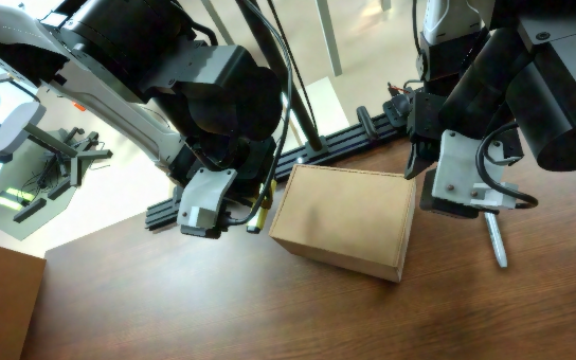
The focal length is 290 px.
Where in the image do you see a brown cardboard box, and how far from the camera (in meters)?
(365, 211), 0.421 meters

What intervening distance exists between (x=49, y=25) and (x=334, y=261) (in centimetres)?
42.9

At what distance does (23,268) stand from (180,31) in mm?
845

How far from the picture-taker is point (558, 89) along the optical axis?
17.8cm

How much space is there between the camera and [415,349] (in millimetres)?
399

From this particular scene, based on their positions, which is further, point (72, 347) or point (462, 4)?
point (72, 347)

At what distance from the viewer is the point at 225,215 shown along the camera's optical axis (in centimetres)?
30.0

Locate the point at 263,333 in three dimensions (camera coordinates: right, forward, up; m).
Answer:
(-0.043, 0.481, -0.261)

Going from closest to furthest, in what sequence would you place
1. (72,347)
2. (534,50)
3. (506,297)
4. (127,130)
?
1. (534,50)
2. (506,297)
3. (127,130)
4. (72,347)

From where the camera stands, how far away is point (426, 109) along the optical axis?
1.002 feet

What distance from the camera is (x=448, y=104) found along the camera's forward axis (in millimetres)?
285

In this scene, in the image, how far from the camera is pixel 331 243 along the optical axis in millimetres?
415

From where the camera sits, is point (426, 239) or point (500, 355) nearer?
point (500, 355)

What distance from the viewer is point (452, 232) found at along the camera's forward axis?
460 millimetres

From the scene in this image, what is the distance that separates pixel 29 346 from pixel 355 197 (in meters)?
0.837

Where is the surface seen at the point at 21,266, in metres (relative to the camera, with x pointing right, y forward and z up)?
(-0.699, 0.723, -0.227)

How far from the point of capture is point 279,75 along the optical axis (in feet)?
1.472

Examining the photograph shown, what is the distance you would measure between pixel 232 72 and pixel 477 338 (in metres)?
0.442
